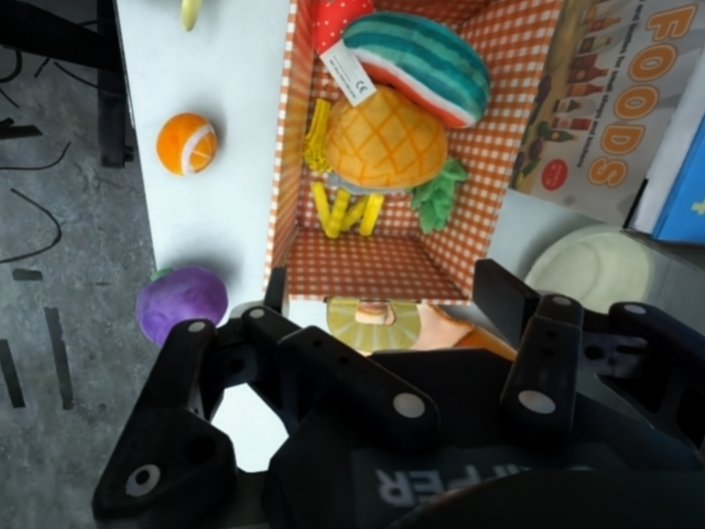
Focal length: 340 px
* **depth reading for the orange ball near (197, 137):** 26 cm
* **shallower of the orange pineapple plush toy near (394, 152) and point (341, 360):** point (341, 360)
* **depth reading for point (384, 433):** 7 cm
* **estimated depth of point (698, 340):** 11 cm
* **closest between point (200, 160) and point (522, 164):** point (200, 160)
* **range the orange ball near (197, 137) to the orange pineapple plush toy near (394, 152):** 16 cm
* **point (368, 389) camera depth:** 8 cm
